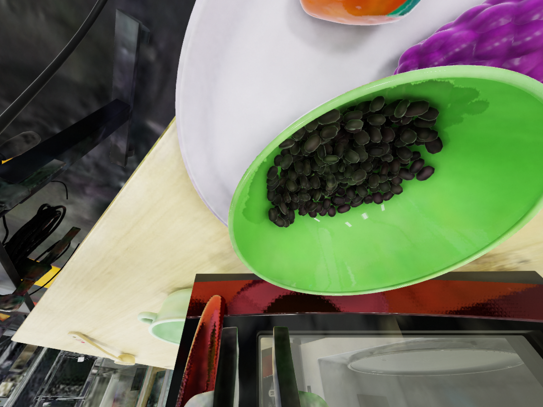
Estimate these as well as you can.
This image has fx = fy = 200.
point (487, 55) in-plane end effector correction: 4.0 inches to the right; 4.9 inches up
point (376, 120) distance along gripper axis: 2.3 inches
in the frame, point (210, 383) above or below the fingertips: below
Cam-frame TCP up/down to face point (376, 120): up
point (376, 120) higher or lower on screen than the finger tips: higher
